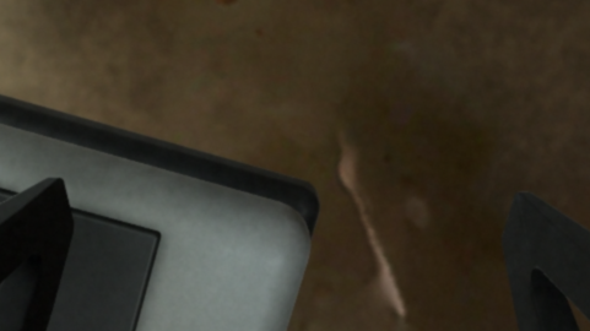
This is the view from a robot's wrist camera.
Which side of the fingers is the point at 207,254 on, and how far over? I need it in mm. 83 millimetres to the left to line up with the point at 207,254.
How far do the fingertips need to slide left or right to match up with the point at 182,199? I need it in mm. For the point at 182,199: 108 millimetres to the left.
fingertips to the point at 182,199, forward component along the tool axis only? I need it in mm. About 306 millimetres along the axis.
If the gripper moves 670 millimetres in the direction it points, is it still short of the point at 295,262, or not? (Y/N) N
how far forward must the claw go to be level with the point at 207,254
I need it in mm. Around 273 millimetres to go.
